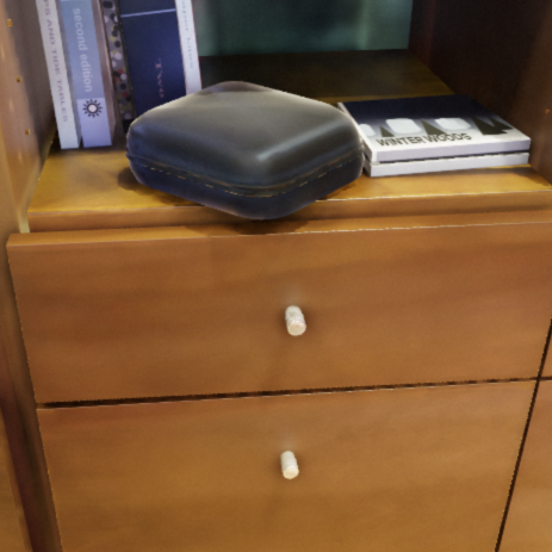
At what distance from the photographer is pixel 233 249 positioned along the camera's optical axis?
1.570ft

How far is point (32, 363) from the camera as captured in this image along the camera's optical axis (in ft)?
1.644

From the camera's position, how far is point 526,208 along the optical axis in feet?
1.674

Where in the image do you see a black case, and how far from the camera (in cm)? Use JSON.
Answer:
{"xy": [180, 140], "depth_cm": 46.5}

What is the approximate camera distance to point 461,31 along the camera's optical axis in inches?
26.04

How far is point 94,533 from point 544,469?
1.133ft

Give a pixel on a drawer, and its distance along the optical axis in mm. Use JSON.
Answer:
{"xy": [311, 477], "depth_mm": 579}

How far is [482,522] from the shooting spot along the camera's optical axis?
624 mm

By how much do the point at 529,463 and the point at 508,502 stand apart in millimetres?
44

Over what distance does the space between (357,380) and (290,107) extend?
18.7 centimetres

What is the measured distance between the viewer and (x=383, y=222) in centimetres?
49.2

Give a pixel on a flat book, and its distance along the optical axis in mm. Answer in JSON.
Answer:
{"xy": [452, 117], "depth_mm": 574}

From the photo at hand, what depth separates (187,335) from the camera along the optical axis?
0.505m

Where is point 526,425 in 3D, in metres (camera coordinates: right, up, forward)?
(0.182, -0.110, 0.582)

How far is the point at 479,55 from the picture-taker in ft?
2.049

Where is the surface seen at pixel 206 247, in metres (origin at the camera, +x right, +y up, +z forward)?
(-0.043, 0.016, 0.475)
